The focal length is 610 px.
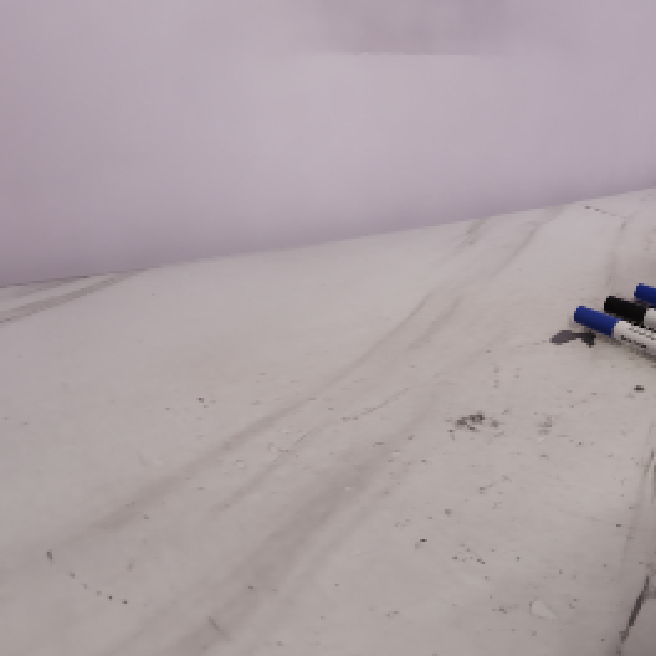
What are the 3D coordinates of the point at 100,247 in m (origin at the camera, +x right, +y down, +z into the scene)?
(-0.193, -0.058, 0.492)

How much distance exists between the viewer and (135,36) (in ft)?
1.425

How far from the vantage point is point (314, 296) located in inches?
17.95

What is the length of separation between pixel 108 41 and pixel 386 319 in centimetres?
30.4

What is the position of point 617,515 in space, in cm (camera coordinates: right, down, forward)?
(11.0, 8.2, 22.2)

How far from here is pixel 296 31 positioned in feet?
1.602

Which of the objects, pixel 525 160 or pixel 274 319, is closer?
pixel 274 319

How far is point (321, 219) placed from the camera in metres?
0.573

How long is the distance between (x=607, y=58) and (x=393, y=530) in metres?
0.686

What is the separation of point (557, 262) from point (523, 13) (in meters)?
0.297

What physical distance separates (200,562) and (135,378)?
149mm

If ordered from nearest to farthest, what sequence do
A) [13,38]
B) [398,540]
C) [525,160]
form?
[398,540] < [13,38] < [525,160]

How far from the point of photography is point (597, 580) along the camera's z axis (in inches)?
7.61

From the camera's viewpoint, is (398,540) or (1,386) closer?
(398,540)

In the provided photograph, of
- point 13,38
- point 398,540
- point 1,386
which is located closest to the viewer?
point 398,540

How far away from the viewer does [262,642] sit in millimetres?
185

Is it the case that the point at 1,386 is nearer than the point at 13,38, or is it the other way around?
the point at 1,386

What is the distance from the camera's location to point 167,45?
0.449m

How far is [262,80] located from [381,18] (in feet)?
0.436

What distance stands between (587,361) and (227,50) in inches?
14.67

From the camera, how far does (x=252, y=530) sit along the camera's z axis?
0.235 metres

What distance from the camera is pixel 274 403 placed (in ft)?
1.054

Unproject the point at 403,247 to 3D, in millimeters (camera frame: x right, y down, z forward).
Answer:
(71, -76, 564)
